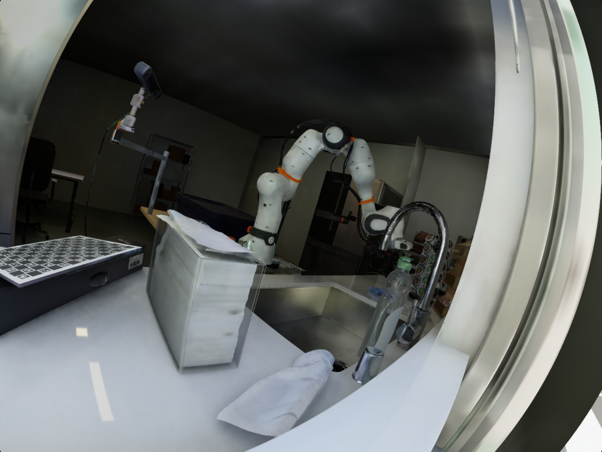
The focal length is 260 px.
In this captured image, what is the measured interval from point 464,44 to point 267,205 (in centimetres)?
190.8

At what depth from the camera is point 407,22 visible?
1.392 metres

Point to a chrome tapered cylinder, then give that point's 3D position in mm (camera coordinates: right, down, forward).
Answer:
(372,356), at (121, 219, 387)

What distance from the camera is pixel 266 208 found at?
1.074 m

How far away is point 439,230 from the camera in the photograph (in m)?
0.579

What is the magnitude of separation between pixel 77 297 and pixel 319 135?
0.996m

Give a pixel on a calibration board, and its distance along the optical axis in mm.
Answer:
(82, 250), 347 mm

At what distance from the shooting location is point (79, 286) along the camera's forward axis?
1.085 ft

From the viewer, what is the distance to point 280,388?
0.927 ft

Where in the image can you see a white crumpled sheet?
(282, 395)

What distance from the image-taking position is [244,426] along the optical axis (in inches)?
7.97

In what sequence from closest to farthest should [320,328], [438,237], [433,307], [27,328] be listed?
1. [27,328]
2. [320,328]
3. [433,307]
4. [438,237]

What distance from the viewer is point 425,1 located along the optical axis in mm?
1113

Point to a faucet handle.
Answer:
(406,334)

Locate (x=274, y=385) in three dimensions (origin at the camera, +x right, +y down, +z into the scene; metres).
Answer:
(-0.034, 0.204, 0.288)

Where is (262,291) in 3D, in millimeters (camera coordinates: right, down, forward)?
(-125, 213, 816)

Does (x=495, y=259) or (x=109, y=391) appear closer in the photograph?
(x=109, y=391)

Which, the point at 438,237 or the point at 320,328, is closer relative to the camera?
the point at 320,328

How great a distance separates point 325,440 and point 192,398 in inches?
7.67

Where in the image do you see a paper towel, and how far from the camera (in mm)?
(202,235), 379 mm

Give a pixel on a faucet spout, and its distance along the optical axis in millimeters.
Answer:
(439, 217), 589 millimeters

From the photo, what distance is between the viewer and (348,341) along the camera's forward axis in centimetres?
92.2

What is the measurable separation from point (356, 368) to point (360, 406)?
232 millimetres
